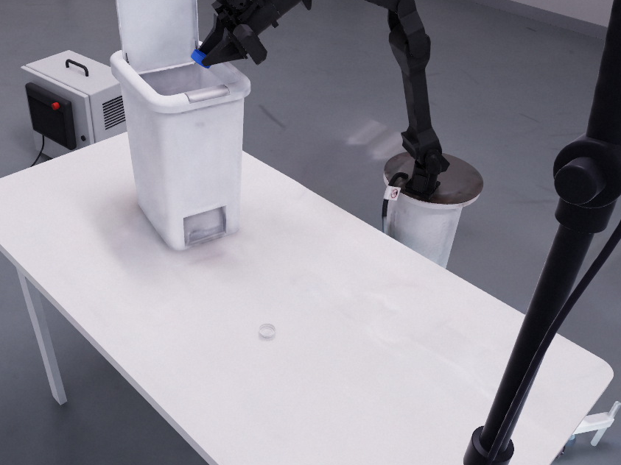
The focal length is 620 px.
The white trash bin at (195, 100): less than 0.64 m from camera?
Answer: nope
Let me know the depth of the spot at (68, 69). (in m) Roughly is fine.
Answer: approximately 2.6 m
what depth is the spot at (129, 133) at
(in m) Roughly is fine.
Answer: approximately 1.2 m
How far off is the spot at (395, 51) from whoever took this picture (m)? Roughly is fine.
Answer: approximately 1.2 m
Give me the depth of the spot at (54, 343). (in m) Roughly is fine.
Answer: approximately 2.0 m
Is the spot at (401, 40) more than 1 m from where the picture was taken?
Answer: yep
